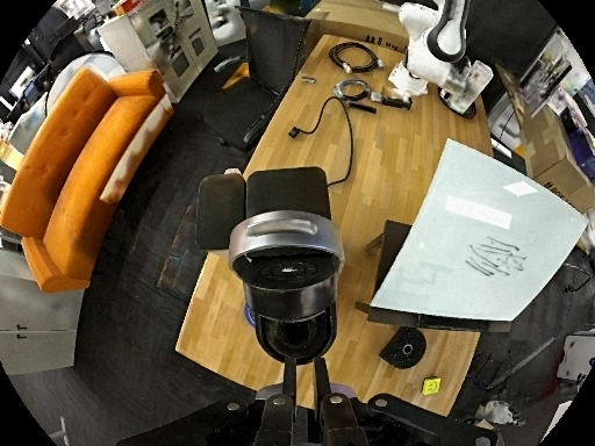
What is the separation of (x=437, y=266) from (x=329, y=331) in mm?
190

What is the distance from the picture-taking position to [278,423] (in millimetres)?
61

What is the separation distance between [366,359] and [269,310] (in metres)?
0.471

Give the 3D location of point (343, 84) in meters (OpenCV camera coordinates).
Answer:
(0.184, -0.557, 0.776)

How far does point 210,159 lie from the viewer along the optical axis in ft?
5.149

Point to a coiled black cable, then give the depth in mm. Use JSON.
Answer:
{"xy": [344, 64], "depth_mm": 800}

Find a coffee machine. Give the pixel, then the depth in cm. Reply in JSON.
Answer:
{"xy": [306, 325], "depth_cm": 34.2}

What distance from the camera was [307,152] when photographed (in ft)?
2.286

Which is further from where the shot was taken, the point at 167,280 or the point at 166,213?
the point at 166,213

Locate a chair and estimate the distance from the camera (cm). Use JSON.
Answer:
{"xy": [231, 110], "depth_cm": 110.1}

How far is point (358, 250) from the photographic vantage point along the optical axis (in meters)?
0.604

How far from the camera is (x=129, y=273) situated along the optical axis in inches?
53.13

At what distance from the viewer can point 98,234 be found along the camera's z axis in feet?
3.868

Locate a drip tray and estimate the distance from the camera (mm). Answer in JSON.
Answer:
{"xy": [401, 330], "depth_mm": 513}

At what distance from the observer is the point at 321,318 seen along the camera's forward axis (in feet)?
1.002

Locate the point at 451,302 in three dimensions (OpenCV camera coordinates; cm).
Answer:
(28.1, 14.5, 32.8)

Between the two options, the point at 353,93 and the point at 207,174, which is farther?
the point at 207,174

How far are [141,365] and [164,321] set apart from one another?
1.539 ft

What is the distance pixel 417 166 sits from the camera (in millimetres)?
670

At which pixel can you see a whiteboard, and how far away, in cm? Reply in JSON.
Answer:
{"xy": [456, 268], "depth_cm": 28.7}

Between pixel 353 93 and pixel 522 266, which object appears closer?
pixel 522 266

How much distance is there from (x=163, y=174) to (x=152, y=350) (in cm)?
133.9
